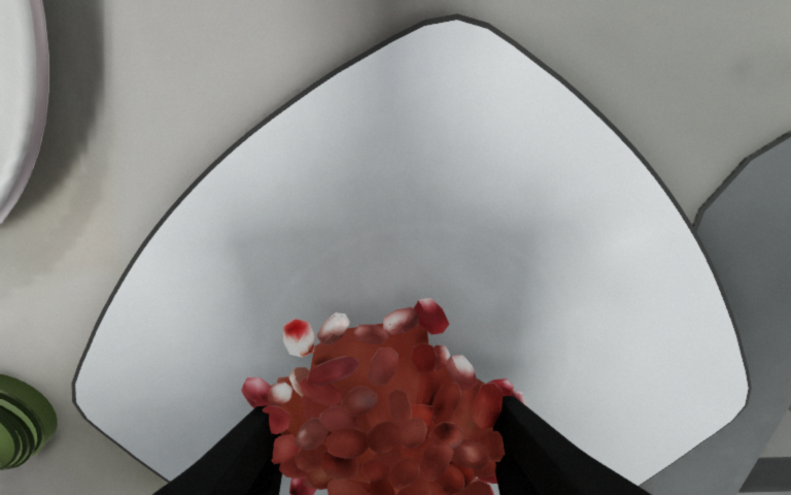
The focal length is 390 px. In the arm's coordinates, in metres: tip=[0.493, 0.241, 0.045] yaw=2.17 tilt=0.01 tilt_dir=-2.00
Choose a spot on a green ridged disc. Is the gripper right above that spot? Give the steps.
Green ridged disc: pixel (23, 434)
Where the gripper would land: (386, 335)
Offset right in the image: about -0.128 m
Offset up in the image: about -0.034 m
Image right, in the arm's axes = (cos(yaw), sin(yaw)) = (cos(2.17), sin(2.17)) = (-0.564, 0.826)
Image up, in the arm's axes = (-sin(yaw), cos(yaw)) = (-0.826, -0.564)
Move = offset right * image right + offset up * image up = -0.128 * (-0.564, 0.826) + (-0.034) * (-0.826, -0.564) = (0.100, -0.087) m
Target = tip + move = (0.493, 0.241) + (0.100, -0.087) = (0.593, 0.154) m
Distance to move = sqrt(0.100^2 + (-0.087)^2) = 0.133 m
Lined up (within 0.02 m)? 0.133 >= 0.02, so no
